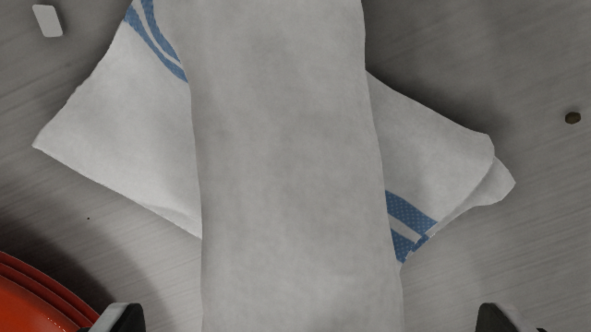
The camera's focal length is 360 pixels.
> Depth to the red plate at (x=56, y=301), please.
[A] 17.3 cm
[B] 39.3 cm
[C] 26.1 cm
A
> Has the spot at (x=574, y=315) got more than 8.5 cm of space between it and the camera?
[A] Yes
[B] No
A
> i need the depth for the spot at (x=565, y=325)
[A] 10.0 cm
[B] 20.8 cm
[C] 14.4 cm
B
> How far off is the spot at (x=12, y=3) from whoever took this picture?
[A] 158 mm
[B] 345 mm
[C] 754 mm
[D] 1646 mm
A
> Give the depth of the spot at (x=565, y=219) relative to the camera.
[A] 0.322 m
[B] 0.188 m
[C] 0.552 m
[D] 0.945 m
B
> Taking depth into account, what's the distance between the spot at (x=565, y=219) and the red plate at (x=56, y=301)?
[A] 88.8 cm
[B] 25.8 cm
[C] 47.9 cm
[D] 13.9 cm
B
